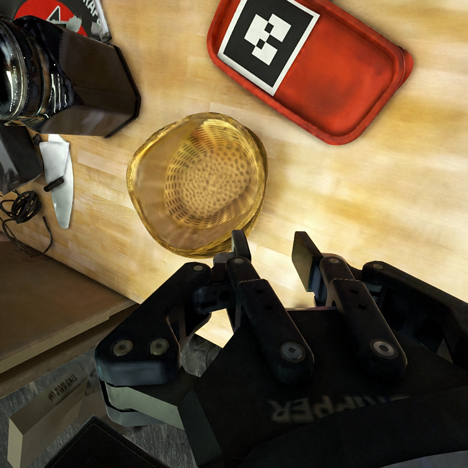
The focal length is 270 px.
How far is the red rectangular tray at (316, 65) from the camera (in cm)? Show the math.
Physical size: about 24.2 cm
Endpoints: (219, 2), (383, 108)
Apparent size = sqrt((383 - 219)^2 + (108 - 2)^2) = 195 px
Depth = focal length * physical size / apparent size = 270 * 24.2 / 195 = 33.5 cm
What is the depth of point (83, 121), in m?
0.39
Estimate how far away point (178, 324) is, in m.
0.10
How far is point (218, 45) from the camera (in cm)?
36.5
